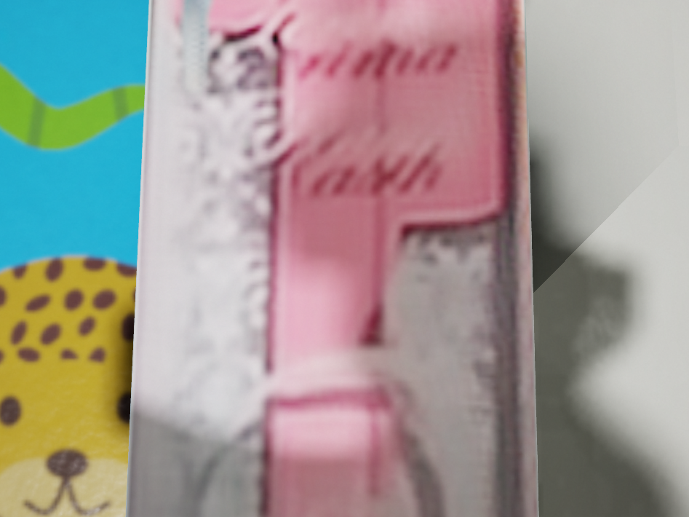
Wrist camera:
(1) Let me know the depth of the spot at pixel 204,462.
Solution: 13.1 centimetres
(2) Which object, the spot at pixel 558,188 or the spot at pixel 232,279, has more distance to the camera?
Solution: the spot at pixel 558,188
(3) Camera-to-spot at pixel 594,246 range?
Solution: 50.1 centimetres
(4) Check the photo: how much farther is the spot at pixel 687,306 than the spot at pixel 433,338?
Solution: 36.2 centimetres
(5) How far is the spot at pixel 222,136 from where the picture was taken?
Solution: 13.9 centimetres
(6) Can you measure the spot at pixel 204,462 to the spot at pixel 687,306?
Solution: 40.3 centimetres
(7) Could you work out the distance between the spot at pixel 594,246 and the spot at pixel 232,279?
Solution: 38.7 centimetres
